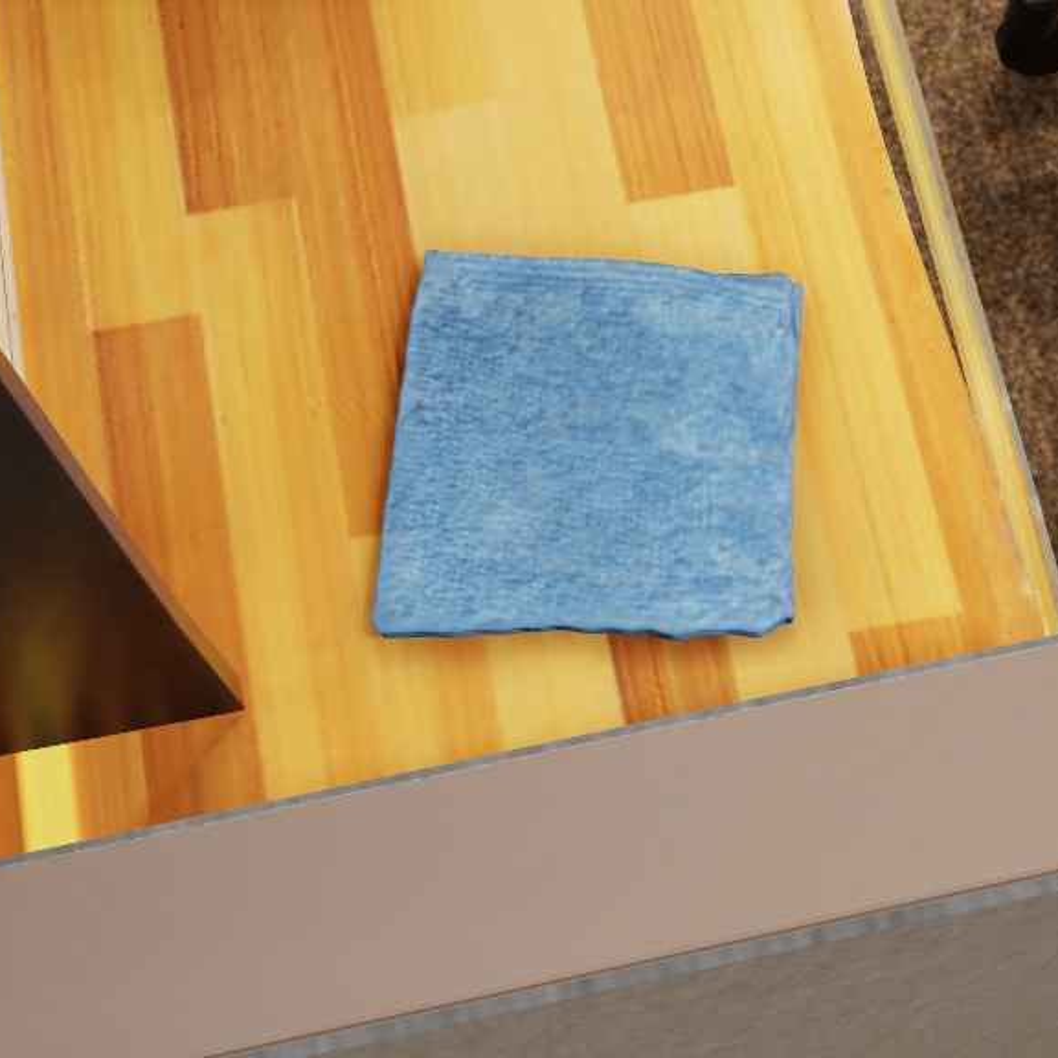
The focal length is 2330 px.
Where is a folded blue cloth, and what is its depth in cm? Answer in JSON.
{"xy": [596, 454], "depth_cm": 59.9}
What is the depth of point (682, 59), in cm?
65.2
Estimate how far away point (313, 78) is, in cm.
65.1
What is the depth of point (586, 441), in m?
0.600
